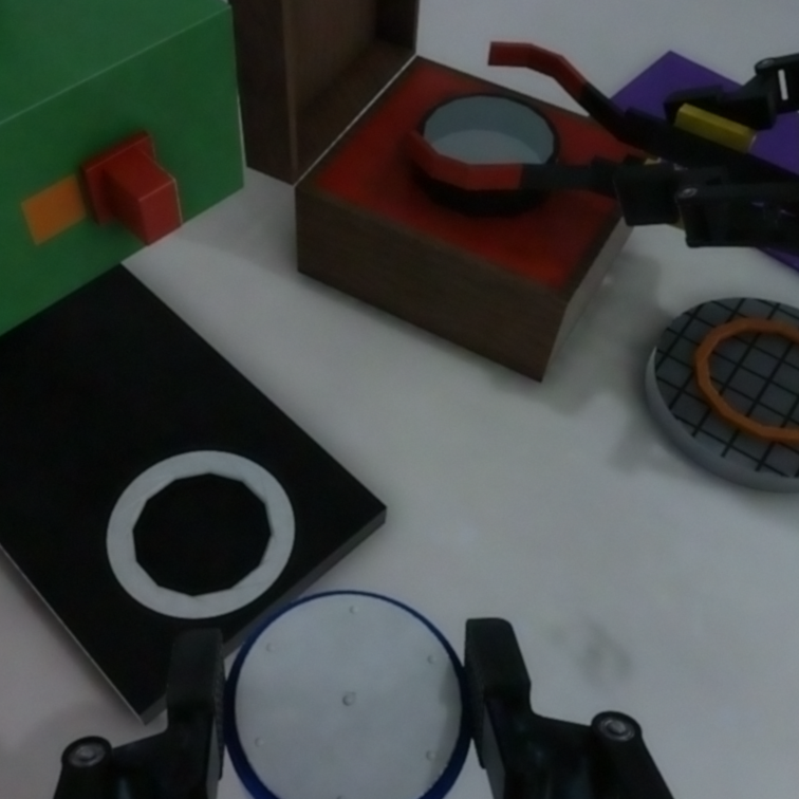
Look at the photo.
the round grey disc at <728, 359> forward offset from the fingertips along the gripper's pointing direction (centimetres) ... 18.7
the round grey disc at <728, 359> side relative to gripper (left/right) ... right
